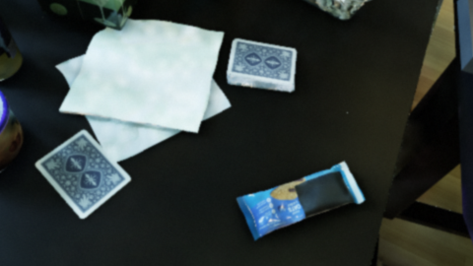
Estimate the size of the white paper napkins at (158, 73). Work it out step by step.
True span ≈ 16.7 cm
Opposite edges: (82, 62), (210, 81)
Span in pixels = sqrt((210 - 82)^2 + (81 - 62)^2) = 129 px
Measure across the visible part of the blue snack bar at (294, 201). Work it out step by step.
True span ≈ 13.7 cm
Opposite edges: (246, 218), (355, 180)
Span in pixels = sqrt((355 - 246)^2 + (218 - 180)^2) = 115 px
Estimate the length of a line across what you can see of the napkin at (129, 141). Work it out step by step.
True span ≈ 4.4 cm
Opposite edges: (127, 157), (133, 122)
Span in pixels = sqrt((133 - 127)^2 + (157 - 122)^2) = 36 px
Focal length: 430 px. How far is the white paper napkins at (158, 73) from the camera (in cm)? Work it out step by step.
Distance = focal length * true span / span in pixels = 430 * 16.7 / 129 = 55.7 cm
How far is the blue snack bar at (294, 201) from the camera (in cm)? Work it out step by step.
Distance = focal length * true span / span in pixels = 430 * 13.7 / 115 = 51.2 cm
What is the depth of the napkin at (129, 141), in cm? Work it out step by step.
Distance = focal length * true span / span in pixels = 430 * 4.4 / 36 = 52.6 cm
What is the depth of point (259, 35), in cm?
63.3
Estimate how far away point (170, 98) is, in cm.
54.0
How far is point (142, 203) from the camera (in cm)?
46.7
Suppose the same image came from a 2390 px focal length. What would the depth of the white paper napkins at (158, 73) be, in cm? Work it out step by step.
Distance = focal length * true span / span in pixels = 2390 * 16.7 / 129 = 309.4 cm
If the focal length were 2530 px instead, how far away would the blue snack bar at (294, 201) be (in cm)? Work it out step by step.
Distance = focal length * true span / span in pixels = 2530 * 13.7 / 115 = 301.4 cm
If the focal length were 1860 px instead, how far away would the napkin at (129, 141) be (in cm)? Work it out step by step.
Distance = focal length * true span / span in pixels = 1860 * 4.4 / 36 = 227.3 cm
